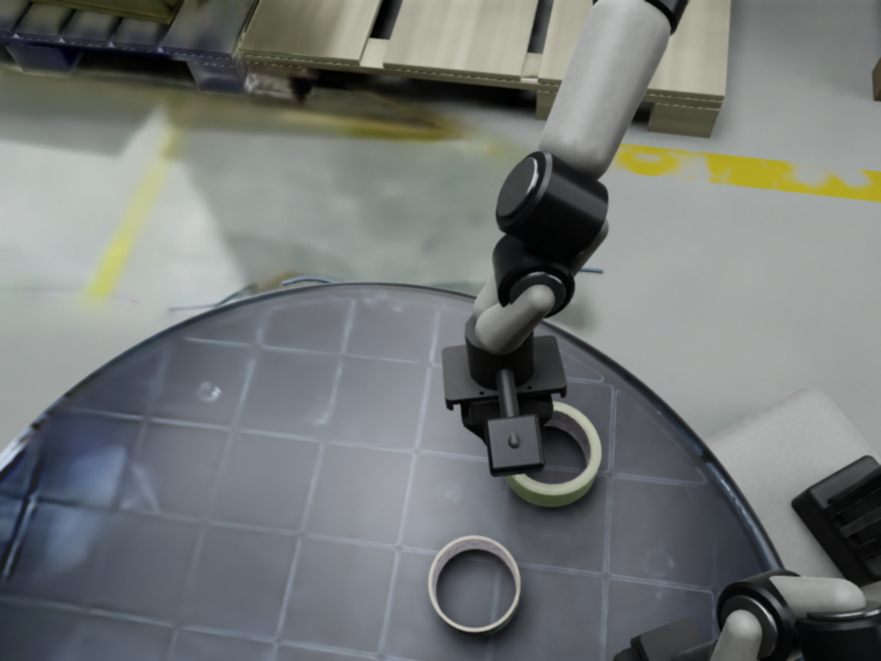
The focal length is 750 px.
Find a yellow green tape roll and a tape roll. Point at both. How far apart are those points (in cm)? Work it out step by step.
Yellow green tape roll: pixel (524, 486), depth ≈ 72.9 cm
Tape roll: pixel (446, 554), depth ≈ 72.4 cm
Offset in the image plane ≈ 9.9 cm
Depth offset = 72.9 - 72.4 = 0.5 cm
Straight-line distance = sqrt(offset in the image plane^2 + depth offset^2) = sqrt(9.9^2 + 0.5^2) = 9.9 cm
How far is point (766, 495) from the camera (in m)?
1.26
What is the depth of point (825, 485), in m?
1.17
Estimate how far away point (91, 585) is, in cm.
76.6
